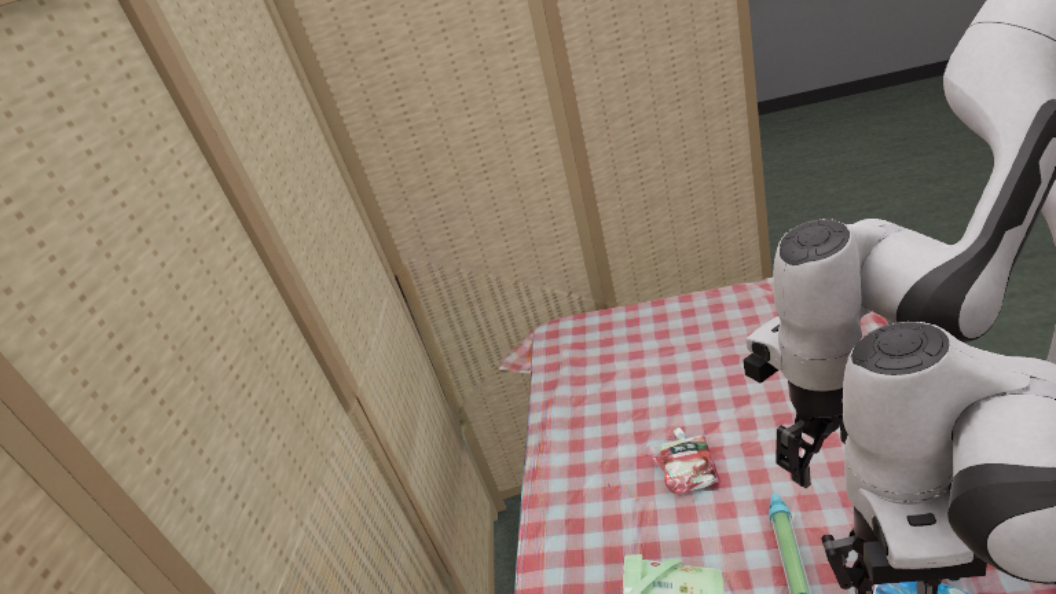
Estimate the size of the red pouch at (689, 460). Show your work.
True size ≈ 8.6 cm
Endpoints: (663, 471), (710, 453)
Size in pixels = sqrt((710 - 663)^2 + (471 - 453)^2) = 50 px
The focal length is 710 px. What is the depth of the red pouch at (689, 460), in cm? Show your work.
Distance from the camera = focal length * true size / size in pixels = 710 * 8.6 / 50 = 122.1 cm
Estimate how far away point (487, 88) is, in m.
1.552
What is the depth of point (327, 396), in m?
1.205
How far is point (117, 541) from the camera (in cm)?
71.6
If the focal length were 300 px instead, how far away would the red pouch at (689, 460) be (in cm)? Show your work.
Distance from the camera = focal length * true size / size in pixels = 300 * 8.6 / 50 = 51.6 cm
